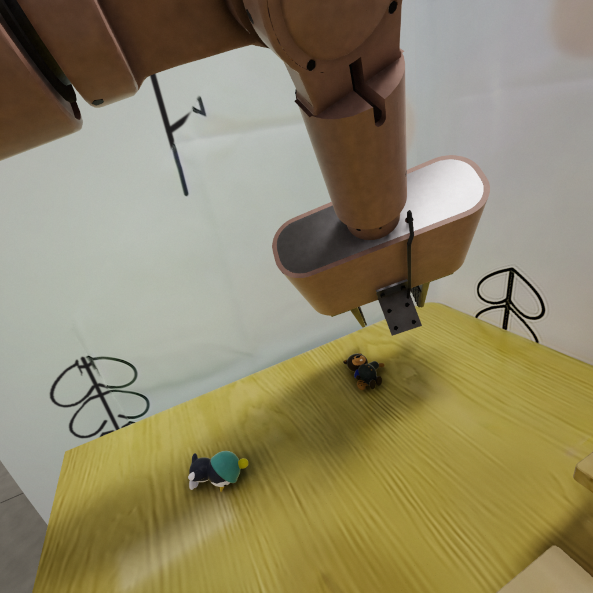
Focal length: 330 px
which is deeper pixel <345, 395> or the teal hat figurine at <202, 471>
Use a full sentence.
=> Given pixel <345, 395> and the teal hat figurine at <202, 471>, the farther one from the lens is pixel <345, 395>.
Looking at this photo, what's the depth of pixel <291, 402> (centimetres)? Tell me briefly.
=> From the lens, pixel <291, 402> is about 38.1 cm away.
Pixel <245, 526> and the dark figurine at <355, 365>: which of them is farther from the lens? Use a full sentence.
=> Checking pixel <245, 526> against the dark figurine at <355, 365>, the farther from the camera turns out to be the dark figurine at <355, 365>.
